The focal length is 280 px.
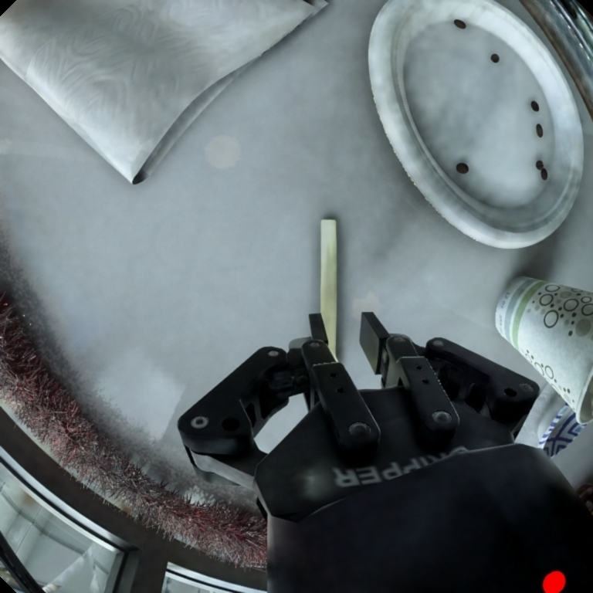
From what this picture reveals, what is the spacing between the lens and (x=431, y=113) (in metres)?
0.149

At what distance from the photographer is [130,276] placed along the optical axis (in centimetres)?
17.6

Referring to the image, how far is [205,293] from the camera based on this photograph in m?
0.183

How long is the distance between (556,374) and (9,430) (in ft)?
1.847

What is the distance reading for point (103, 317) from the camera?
185mm

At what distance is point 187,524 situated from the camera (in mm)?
216

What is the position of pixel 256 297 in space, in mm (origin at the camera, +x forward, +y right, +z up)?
(186, -26, -1)

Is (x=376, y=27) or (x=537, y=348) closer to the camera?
(x=376, y=27)

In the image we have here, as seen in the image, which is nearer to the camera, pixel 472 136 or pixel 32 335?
pixel 472 136

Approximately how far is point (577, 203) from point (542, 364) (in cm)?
18.2

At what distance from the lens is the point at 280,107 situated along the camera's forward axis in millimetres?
148

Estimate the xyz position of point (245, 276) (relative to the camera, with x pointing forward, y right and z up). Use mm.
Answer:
(181, -34, 13)

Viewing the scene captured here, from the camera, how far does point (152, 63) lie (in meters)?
0.117

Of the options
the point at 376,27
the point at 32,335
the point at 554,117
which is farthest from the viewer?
the point at 32,335

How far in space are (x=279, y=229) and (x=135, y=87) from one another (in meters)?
0.135

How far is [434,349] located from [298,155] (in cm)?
13.4

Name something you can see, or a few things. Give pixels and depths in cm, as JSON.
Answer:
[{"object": "white plate", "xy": [421, 92], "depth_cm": 14.4}]

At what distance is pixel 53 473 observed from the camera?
21.7 cm
